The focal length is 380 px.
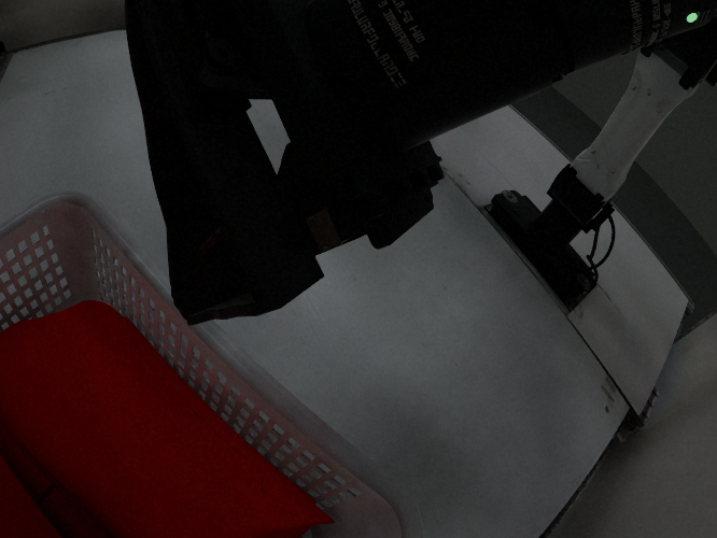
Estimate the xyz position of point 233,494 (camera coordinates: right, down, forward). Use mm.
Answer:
(-79, 141, 197)

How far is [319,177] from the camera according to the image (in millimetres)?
83

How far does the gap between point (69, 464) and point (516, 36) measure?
0.299 m

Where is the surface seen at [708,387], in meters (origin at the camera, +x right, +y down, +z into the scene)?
(0.463, 0.162, 0.325)

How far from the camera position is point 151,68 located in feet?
0.272

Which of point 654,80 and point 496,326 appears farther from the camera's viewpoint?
point 496,326

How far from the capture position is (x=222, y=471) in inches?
8.02

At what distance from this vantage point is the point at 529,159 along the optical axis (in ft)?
2.381

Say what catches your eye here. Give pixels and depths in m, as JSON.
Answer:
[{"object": "white plastic basket", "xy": [395, 521], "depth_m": 0.169}]

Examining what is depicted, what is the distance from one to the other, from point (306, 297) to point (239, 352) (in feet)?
0.556

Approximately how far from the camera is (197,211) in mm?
112

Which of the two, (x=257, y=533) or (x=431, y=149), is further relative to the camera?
(x=257, y=533)

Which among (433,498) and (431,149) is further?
(433,498)

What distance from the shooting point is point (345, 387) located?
31.8 centimetres

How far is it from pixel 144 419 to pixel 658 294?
0.852 m

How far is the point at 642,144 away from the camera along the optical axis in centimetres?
29.3

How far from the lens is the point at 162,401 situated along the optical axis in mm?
217

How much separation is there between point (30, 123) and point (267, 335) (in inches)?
19.41
